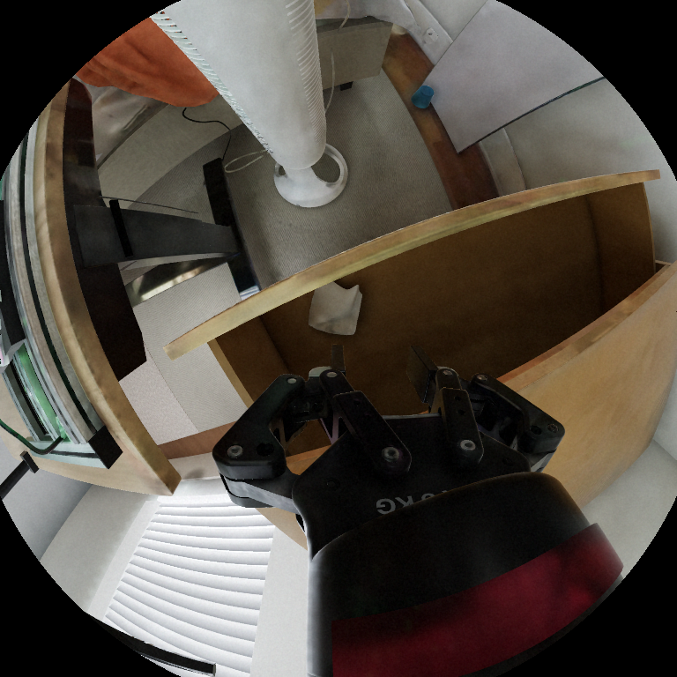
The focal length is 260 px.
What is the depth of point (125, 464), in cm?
21.4
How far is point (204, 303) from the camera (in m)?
0.926
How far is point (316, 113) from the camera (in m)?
0.295
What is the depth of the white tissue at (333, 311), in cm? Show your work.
Real size ~ 7.2 cm
Endpoints: (330, 333), (338, 285)
Size in the image = sqrt((338 - 330)**2 + (333 - 285)**2) = 49 px
Distance from the camera = focal length * real size / size in the image = 260 * 7.2 / 49 = 38.2 cm
